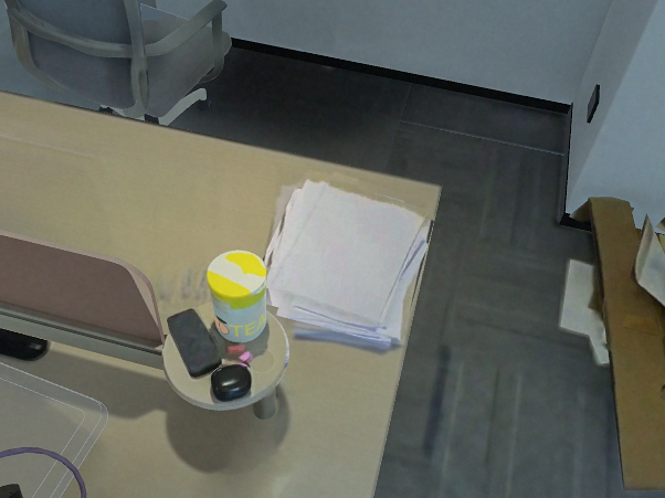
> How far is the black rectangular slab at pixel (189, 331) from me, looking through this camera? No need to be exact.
I'd estimate 1.1 m.
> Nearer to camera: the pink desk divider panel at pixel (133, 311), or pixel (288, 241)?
The pink desk divider panel at pixel (133, 311), I think.
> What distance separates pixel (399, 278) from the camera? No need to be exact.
Roughly 1.3 m.
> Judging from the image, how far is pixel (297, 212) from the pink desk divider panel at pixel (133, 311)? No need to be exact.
Approximately 0.5 m.
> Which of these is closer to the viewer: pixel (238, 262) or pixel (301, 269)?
Pixel (238, 262) is closer to the camera.
